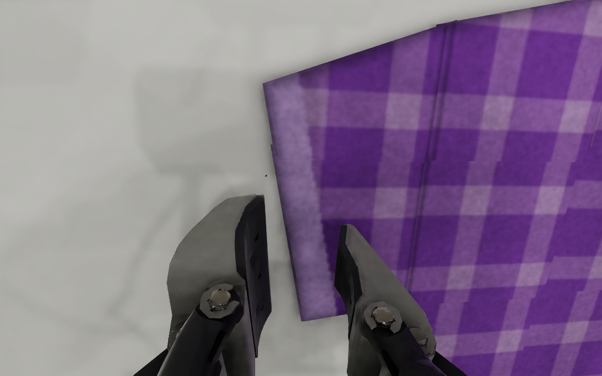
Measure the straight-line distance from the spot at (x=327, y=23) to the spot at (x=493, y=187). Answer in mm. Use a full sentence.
The distance of the spot at (x=327, y=23) from the spot at (x=493, y=187) is about 104mm.

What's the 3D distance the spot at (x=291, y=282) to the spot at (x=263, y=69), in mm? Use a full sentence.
The segment joining the spot at (x=291, y=282) and the spot at (x=263, y=69) has a length of 95mm.

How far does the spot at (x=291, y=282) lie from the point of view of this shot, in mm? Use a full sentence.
From where the picture was taken, the spot at (x=291, y=282) is about 143mm away.

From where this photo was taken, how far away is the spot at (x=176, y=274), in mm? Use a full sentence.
The camera sees the spot at (x=176, y=274) at a depth of 76mm.

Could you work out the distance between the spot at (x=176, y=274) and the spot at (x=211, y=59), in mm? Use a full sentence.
The distance separating the spot at (x=176, y=274) and the spot at (x=211, y=59) is roughly 80mm.

